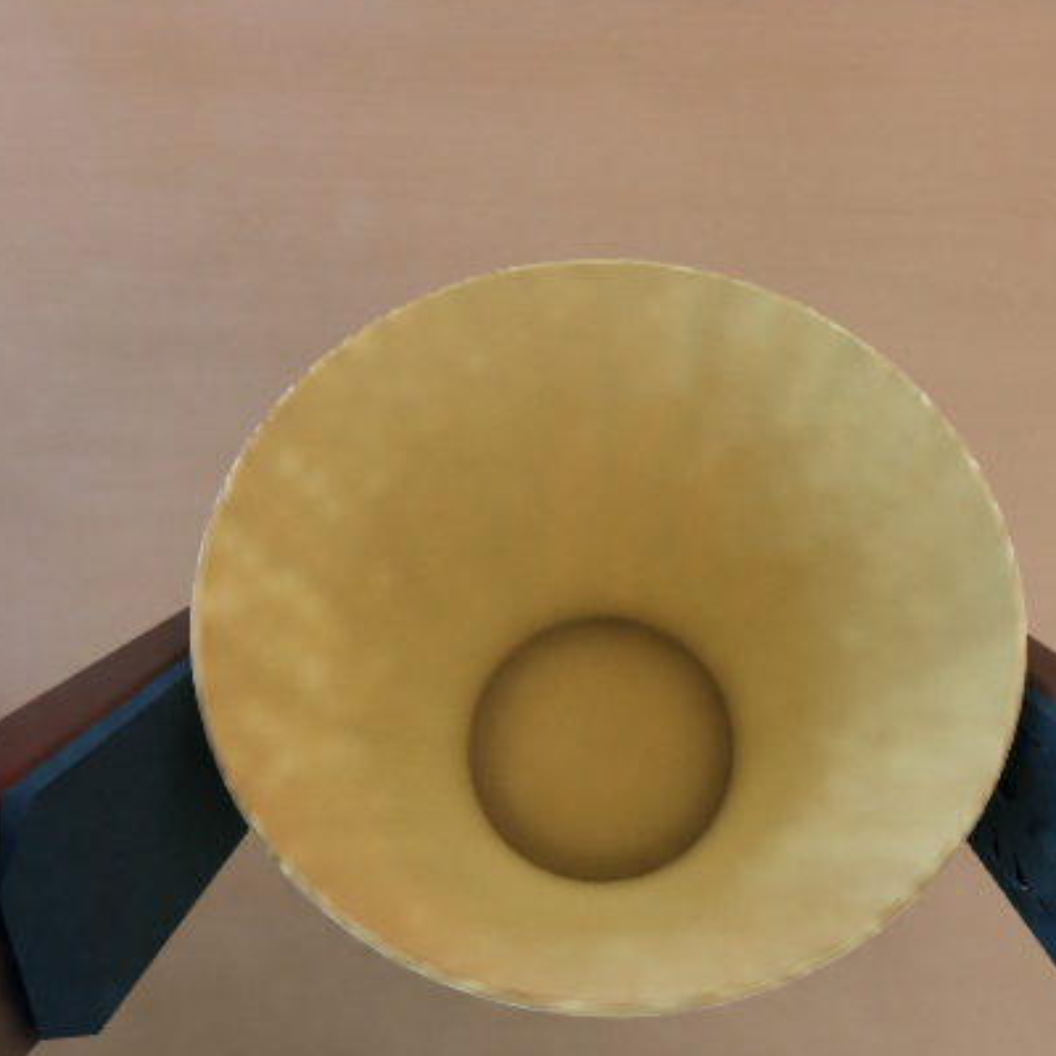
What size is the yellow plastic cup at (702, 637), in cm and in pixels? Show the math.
Physical span ≈ 7.5 cm
Opposite edges: (190, 637), (1026, 637)
Apparent span = 1026 - 190 = 836 px
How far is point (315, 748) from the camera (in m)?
0.073
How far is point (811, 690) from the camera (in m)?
0.105
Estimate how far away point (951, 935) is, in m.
0.162
